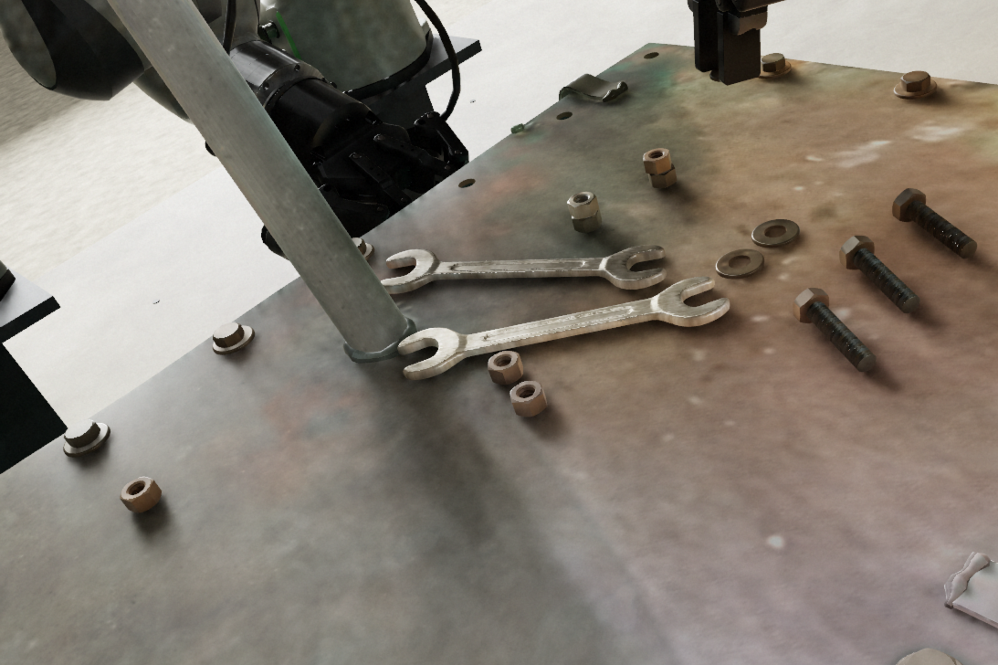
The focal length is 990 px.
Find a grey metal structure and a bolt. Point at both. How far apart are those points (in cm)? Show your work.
Grey metal structure: pixel (228, 132), depth ≈ 45.5 cm
Bolt: pixel (912, 197), depth ≈ 46.4 cm
Gap across the image ≈ 31.9 cm
Depth gap = 46.4 - 45.5 = 0.9 cm
Straight-line distance = √(gap across the image² + depth gap²) = √(31.9² + 0.9²) = 31.9 cm
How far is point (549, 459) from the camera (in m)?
0.410
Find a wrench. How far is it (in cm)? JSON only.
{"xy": [414, 279], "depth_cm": 53.1}
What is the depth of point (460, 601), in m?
0.364
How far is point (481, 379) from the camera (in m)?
0.462
